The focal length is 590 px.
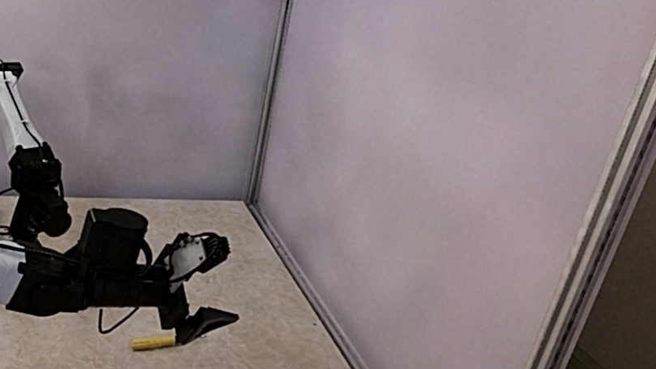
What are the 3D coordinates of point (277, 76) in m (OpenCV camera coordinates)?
(-0.153, -0.322, 1.771)

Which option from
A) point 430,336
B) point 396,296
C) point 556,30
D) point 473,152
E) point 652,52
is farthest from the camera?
point 396,296

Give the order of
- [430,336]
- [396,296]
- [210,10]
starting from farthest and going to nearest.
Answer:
[210,10], [396,296], [430,336]

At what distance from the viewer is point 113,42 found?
1572 millimetres

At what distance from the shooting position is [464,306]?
0.972 metres

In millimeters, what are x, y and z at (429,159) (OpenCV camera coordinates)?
(182, -45, 1074)

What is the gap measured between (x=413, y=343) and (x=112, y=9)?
113.7 cm

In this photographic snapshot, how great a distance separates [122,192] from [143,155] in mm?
132

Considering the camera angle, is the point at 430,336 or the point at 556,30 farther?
the point at 430,336

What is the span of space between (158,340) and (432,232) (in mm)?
556

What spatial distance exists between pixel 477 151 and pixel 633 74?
28.1cm

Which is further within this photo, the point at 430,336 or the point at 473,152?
the point at 430,336

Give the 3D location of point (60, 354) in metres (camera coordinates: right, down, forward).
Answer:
(-0.485, 0.309, 1.047)

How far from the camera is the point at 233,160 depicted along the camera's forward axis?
1853mm

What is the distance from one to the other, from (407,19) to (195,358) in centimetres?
77.0

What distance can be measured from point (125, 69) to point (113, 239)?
1036 mm

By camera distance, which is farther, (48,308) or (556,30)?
(556,30)

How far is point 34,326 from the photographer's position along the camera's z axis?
3.618 ft

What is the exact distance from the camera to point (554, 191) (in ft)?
2.677

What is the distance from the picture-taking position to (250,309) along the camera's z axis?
1.308 meters

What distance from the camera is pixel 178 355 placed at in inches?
43.90

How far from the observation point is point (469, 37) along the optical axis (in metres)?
0.988

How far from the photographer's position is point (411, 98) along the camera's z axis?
3.727 feet
